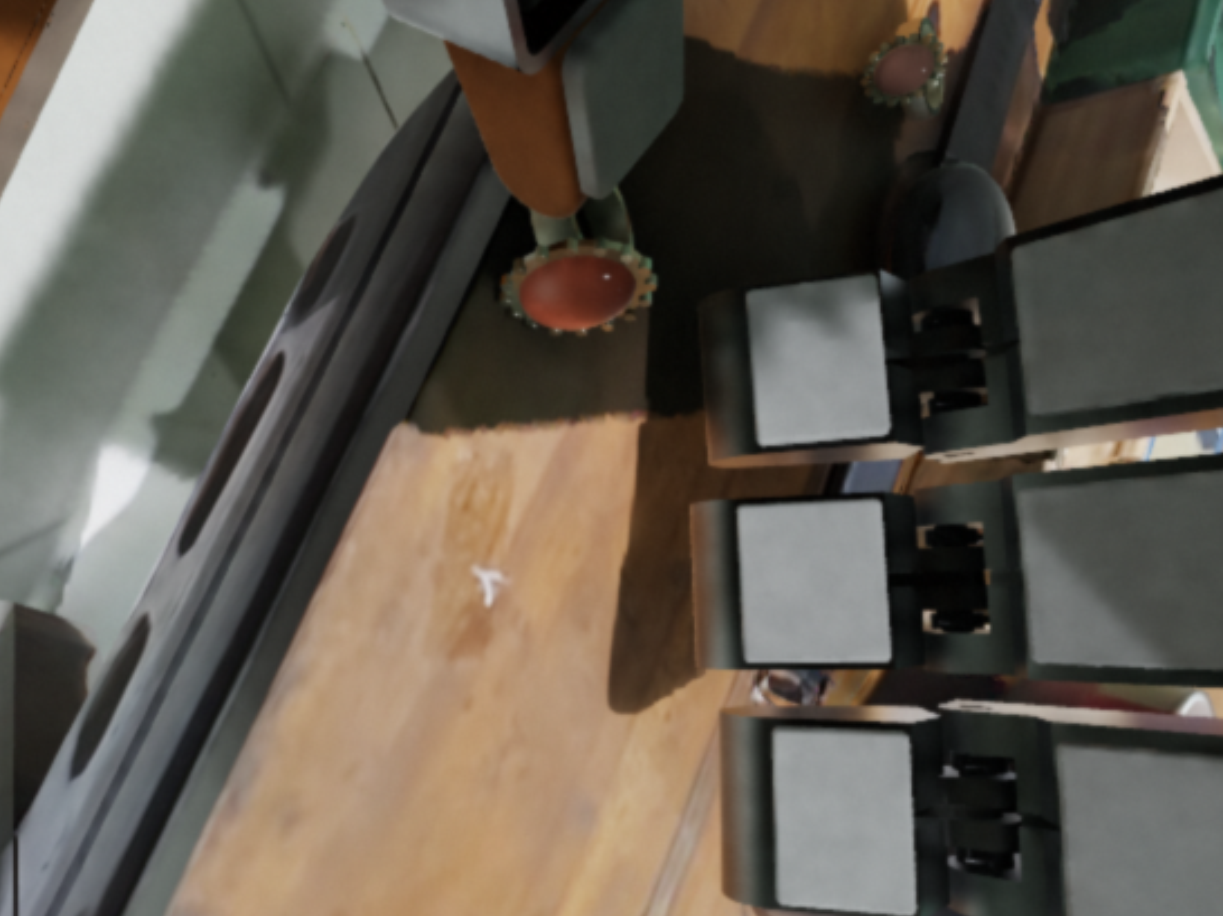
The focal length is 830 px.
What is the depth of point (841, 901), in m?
0.122
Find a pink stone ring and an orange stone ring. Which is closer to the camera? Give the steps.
Pink stone ring: pixel (917, 48), depth ≈ 17.8 cm
Orange stone ring: pixel (556, 276), depth ≈ 12.7 cm
Comparison: 12.7 < 17.8
Answer: orange stone ring
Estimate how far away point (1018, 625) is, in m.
0.127
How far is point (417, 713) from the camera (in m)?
0.140
